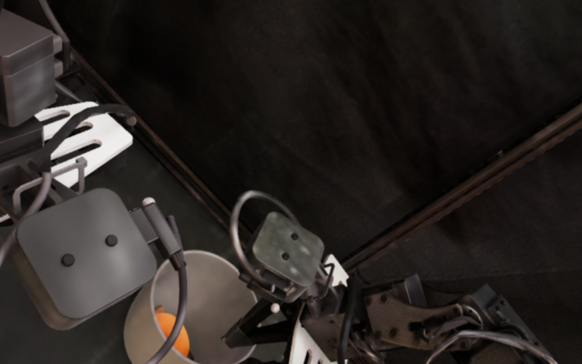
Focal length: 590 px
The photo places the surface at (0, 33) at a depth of 0.238 m.
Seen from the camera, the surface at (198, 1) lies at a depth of 0.684 m.
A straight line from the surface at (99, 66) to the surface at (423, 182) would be 0.459 m long.
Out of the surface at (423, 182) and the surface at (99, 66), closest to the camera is the surface at (423, 182).
